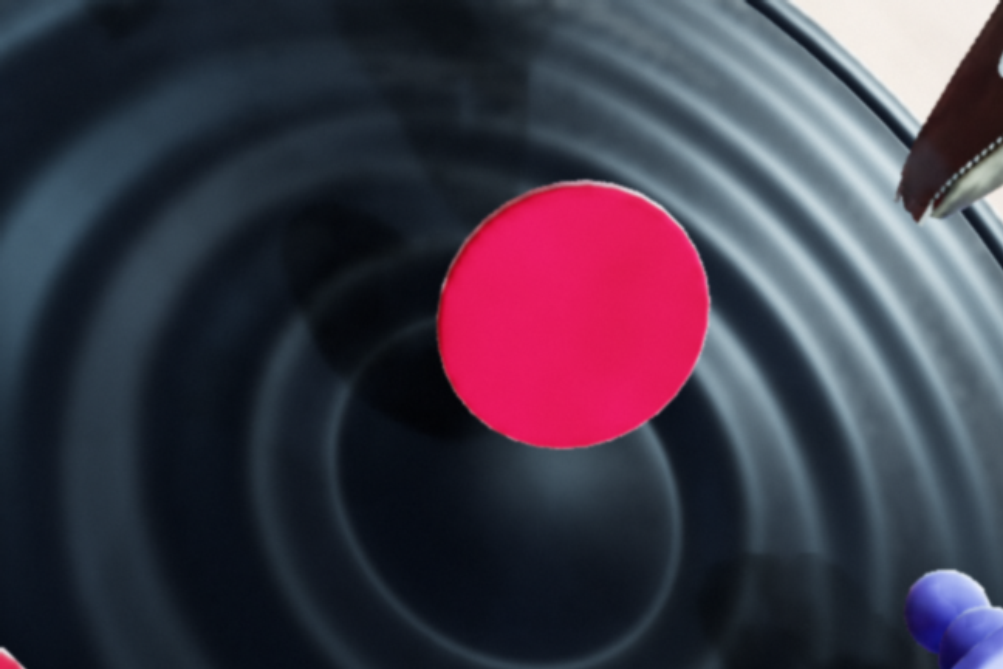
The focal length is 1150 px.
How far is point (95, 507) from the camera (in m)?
0.16
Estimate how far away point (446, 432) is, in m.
0.19
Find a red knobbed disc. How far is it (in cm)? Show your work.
Pixel: (613, 327)
Edge pixels: (473, 413), (671, 215)
Size in pixels = √((671 − 473)² + (413 − 215)²) = 280 px
Real size ≈ 4.2 cm
Depth = focal length × real size / size in pixels = 1150 × 4.2 / 280 = 17.2 cm
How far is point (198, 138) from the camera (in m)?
0.19
